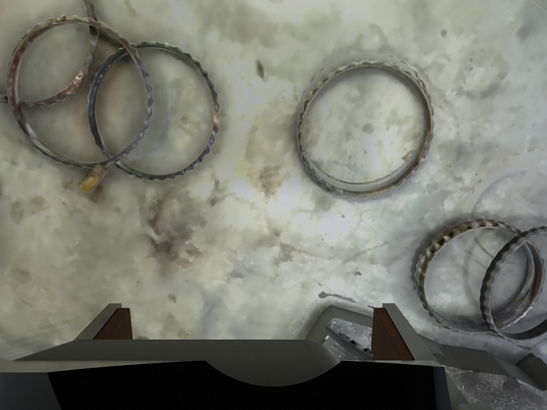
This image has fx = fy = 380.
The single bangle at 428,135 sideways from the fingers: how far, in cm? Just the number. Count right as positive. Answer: 8.0
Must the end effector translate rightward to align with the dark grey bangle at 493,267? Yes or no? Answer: yes
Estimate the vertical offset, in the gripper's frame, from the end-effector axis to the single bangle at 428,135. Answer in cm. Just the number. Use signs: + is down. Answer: -5.5
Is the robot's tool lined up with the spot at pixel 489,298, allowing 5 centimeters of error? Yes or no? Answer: no
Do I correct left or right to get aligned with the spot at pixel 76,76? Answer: left
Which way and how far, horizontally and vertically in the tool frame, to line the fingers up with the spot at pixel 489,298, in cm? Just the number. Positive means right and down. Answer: [11.0, 2.1]
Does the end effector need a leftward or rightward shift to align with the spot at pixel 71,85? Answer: left
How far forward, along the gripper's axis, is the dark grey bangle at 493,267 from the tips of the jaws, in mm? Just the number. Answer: 63
